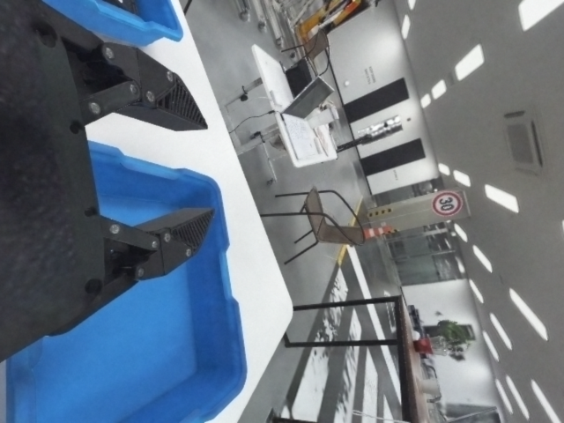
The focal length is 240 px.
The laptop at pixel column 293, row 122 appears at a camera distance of 125.4 cm.
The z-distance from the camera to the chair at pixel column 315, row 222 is 209.9 cm.
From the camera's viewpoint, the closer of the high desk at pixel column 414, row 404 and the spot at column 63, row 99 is the spot at column 63, row 99.
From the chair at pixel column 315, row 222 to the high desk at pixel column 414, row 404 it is 138.6 cm.
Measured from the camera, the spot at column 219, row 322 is 36.5 cm away.
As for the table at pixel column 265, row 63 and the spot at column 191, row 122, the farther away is the table at pixel column 265, row 63.
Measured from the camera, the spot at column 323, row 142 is 178.8 cm away.
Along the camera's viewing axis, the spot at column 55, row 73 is 6.1 cm out.
